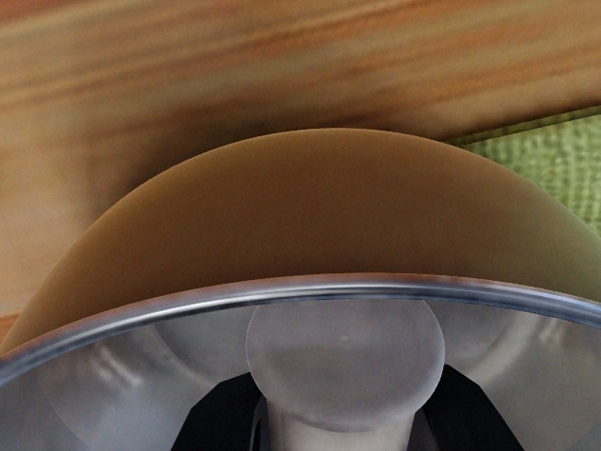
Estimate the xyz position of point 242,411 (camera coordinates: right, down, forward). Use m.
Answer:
(-0.009, 0.029, 0.097)

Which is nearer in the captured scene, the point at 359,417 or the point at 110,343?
the point at 359,417

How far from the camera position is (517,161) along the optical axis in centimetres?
10.4

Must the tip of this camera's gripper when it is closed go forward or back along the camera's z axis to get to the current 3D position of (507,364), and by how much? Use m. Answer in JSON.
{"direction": "forward", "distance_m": 0.022}

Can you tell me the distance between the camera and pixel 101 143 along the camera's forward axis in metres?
0.11

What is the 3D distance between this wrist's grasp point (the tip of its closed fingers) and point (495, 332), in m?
0.04

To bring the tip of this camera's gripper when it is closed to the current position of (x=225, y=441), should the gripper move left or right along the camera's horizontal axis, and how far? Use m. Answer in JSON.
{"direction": "left", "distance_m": 0.018}

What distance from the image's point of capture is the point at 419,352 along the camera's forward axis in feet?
0.30

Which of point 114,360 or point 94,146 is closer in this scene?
point 94,146

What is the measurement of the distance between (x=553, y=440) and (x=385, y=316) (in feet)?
0.20

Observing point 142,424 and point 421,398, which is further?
point 142,424

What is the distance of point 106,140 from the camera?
0.355 ft

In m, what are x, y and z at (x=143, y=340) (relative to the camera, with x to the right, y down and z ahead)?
(-0.034, 0.025, 0.135)

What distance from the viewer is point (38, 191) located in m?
0.12

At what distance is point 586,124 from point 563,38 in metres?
0.01

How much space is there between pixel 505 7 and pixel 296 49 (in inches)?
1.26

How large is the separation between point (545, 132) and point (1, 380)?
0.09 meters

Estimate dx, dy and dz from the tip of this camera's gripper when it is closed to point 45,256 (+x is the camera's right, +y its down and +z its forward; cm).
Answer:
(-5.9, -3.1, 1.1)

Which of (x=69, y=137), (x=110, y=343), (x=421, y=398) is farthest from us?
(x=110, y=343)

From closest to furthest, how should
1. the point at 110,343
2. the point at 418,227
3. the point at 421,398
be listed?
1. the point at 418,227
2. the point at 421,398
3. the point at 110,343

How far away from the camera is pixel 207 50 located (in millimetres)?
97

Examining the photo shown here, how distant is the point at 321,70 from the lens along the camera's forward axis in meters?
0.10

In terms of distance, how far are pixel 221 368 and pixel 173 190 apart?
74 mm

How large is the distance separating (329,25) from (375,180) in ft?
0.11

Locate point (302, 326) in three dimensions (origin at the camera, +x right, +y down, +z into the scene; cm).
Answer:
(0.0, 1.6, 9.7)

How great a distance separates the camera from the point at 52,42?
9.6 centimetres

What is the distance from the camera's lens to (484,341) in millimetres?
136
